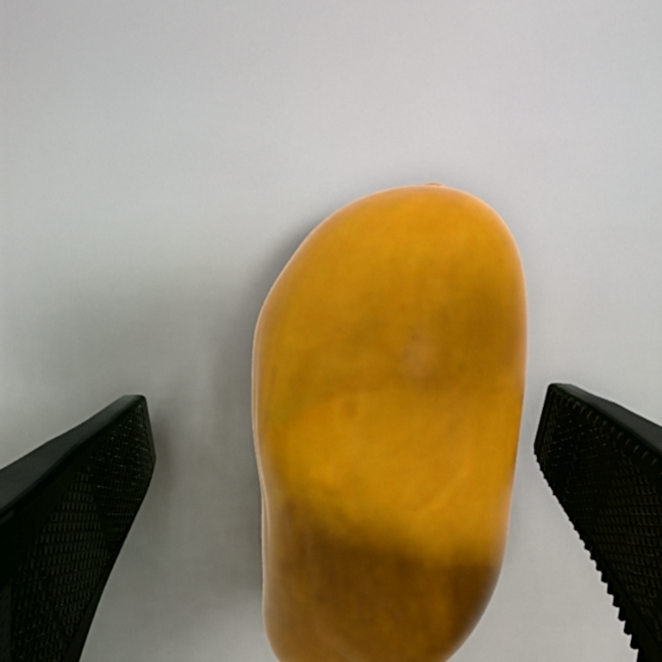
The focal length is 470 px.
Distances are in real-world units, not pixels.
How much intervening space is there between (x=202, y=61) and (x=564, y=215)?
0.345ft

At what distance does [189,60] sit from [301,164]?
0.127 ft

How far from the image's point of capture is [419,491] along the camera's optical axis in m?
0.082

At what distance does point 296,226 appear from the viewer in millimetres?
130

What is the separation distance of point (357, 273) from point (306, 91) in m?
0.067

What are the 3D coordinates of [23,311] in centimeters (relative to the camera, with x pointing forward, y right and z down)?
(13.4, -8.8, -0.6)

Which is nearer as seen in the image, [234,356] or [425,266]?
[425,266]

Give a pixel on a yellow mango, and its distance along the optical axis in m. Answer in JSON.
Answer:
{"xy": [420, 496], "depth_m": 0.082}

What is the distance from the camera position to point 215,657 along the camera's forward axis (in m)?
0.155

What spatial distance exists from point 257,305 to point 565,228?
8.9cm

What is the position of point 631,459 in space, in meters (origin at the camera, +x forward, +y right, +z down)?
(0.089, 0.057, 0.024)

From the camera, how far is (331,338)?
8.3 cm

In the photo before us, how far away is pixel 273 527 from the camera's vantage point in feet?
0.321

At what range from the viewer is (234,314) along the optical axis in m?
0.134

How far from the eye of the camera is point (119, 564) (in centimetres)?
14.9

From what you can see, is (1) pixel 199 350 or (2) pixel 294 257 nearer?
(2) pixel 294 257

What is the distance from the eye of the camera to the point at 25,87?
0.405 feet
